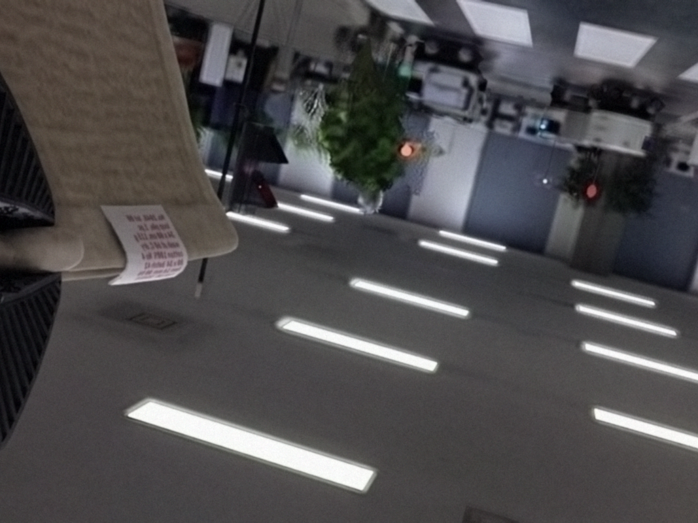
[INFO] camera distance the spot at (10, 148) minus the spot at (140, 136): -97 mm.
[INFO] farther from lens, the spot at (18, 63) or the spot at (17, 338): The spot at (18, 63).
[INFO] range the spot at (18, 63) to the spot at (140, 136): 47 mm.
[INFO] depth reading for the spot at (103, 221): 239 mm.
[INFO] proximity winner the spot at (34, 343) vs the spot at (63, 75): The spot at (34, 343).
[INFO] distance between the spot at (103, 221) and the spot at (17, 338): 73 mm.
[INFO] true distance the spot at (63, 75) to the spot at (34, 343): 99 mm.
